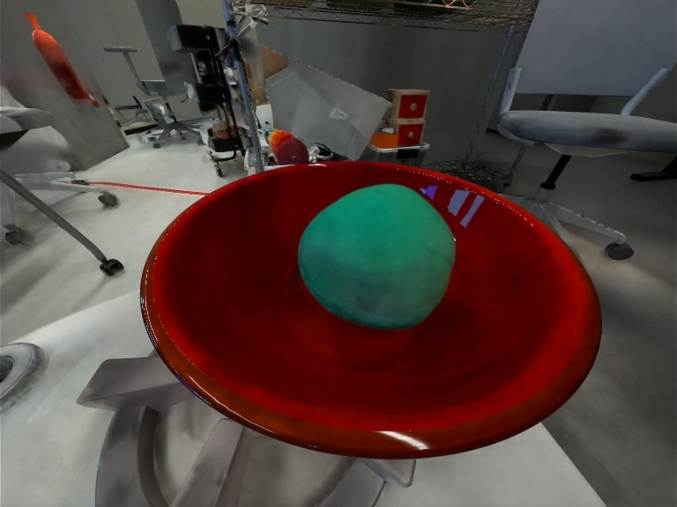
What depth does the camera see the green ball at (393, 230) at? Answer in a sentence. I'd say 73 mm.
Does the spot at pixel (45, 494) appear deeper in the image than the spot at pixel (556, 169)? Return a boolean. false
How far into the scene is the spot at pixel (400, 176), counting from the camera? Tell me briefly. 150 mm from the camera.
From where this photo was taken, how far away is the spot at pixel (226, 63)? Tell me briefly. 1232 mm from the camera.
What's the camera depth reading for the spot at pixel (311, 379)? Tell me briefly. Depth: 79 mm.
Please compare the spot at pixel (407, 182) and the spot at pixel (218, 331) and say which is nearer to the camera. Answer in a sentence. The spot at pixel (218, 331) is nearer.
How far is the green ball at (393, 230) located from the spot at pixel (400, 176)? Tell me briefly. Approximately 92 mm.
